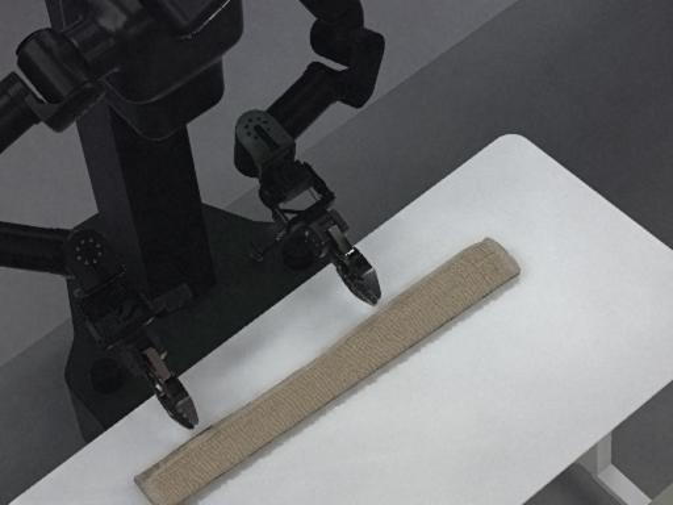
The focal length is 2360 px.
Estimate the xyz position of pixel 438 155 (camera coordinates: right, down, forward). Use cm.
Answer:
(23.2, -22.0, 537.9)

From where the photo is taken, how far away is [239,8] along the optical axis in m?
3.952

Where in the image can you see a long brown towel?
(306, 384)

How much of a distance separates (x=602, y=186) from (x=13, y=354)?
135.9cm

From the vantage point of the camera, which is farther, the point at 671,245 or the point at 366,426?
the point at 671,245

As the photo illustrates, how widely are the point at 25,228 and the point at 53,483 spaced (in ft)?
1.427

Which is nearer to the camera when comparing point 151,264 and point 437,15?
point 151,264

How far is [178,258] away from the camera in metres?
4.640

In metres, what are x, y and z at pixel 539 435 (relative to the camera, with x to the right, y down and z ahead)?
(0.339, 0.306, 3.947)

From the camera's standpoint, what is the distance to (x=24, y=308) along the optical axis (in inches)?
204.42

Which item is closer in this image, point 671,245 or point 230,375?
point 230,375

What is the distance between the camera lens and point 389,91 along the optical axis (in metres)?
5.510

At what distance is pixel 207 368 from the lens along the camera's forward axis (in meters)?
4.088

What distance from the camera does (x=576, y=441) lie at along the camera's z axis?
3935 millimetres

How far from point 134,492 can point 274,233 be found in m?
0.504

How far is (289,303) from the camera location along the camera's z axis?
4.161 meters

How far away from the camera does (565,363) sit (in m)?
4.033

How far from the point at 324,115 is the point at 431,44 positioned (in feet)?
1.080
